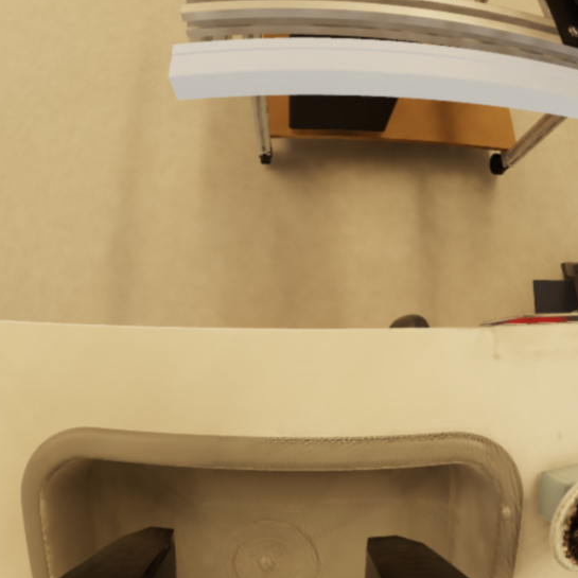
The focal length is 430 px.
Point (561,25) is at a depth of 17.3 cm.
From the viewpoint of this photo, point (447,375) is 18.2 cm away.
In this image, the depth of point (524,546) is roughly 16.8 cm.
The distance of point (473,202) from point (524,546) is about 68.8 cm.
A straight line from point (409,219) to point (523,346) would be 58.8 cm long.
